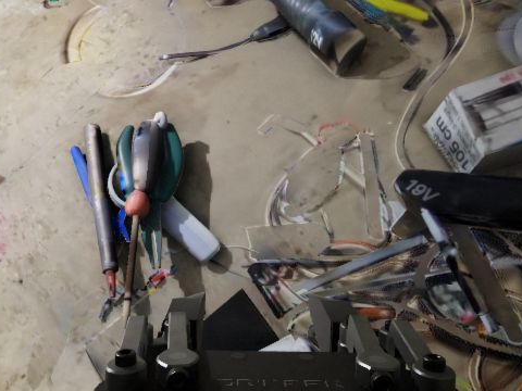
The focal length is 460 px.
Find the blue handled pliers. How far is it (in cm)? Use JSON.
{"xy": [77, 158], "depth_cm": 49.0}
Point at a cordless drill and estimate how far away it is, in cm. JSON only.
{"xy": [338, 41], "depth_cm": 50.5}
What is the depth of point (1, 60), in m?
0.55
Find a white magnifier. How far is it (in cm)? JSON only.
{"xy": [183, 223], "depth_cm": 46.2}
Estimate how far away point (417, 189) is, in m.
0.47
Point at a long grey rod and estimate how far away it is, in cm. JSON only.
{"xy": [98, 201], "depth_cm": 45.7}
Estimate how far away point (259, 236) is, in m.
0.48
